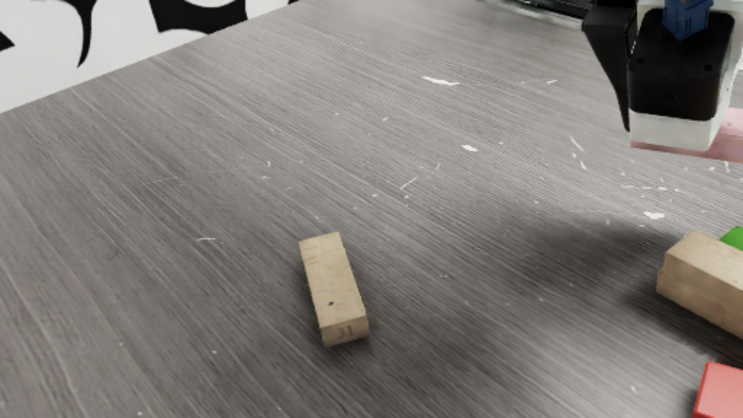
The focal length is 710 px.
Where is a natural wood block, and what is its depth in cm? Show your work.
Pixel: (327, 296)
Opposite edges: (312, 294), (355, 283)
Apparent span = sqrt((355 - 312)**2 + (294 - 283)**2) = 44 px
Actual span ~ 2.4 cm
Depth = focal length * actual span / apparent span = 710 * 2.4 / 44 = 38.7 cm
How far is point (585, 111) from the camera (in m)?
0.52
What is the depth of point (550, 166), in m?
0.47
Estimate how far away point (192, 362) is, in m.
0.36
